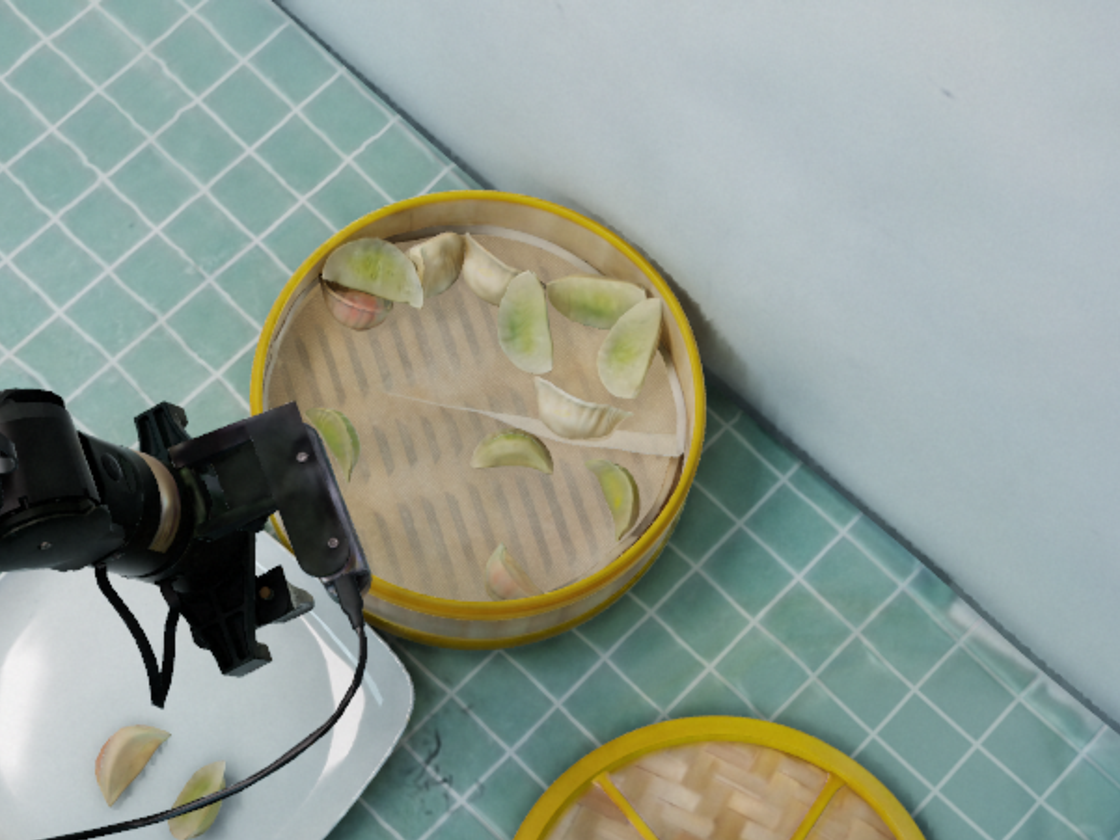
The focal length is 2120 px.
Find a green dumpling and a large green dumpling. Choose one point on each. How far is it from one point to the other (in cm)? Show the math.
Green dumpling: pixel (520, 336), depth ≈ 123.4 cm
Large green dumpling: pixel (394, 272), depth ≈ 122.8 cm
Gap in the image plane ≈ 8.2 cm
Depth gap = 123.4 − 122.8 = 0.6 cm
Total distance = √(gap in the image plane² + depth gap²) = √(8.2² + 0.6²) = 8.2 cm
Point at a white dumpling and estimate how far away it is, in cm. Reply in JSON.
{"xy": [584, 425], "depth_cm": 121.6}
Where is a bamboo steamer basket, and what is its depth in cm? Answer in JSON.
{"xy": [409, 215], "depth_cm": 123.9}
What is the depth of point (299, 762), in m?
1.187
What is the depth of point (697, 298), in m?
1.227
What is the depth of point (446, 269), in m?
1.247
